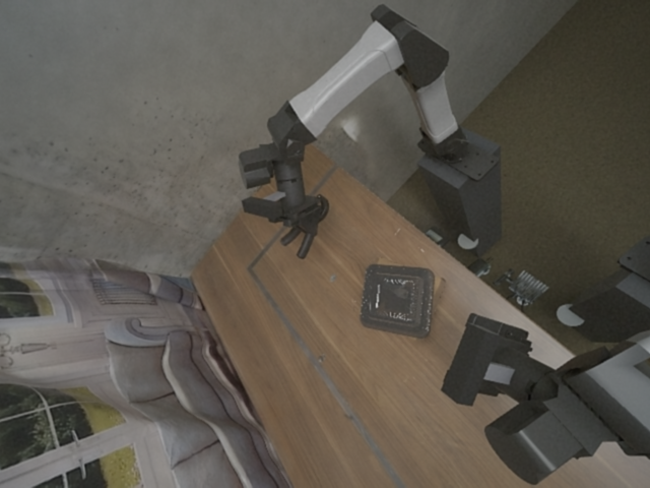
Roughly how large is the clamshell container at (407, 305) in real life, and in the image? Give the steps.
True size ≈ 15.0 cm
Edge pixels: (362, 297), (432, 305)
Size in pixels = √((432 − 362)² + (305 − 297)²) = 70 px
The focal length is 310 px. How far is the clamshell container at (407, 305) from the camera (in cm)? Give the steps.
Depth = focal length × true size ÷ size in pixels = 310 × 15.0 ÷ 70 = 66.4 cm
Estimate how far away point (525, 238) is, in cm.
140.7
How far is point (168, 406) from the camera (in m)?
0.811
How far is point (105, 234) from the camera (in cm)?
100.1
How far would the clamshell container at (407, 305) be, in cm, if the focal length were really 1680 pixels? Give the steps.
Depth = focal length × true size ÷ size in pixels = 1680 × 15.0 ÷ 70 = 360.0 cm
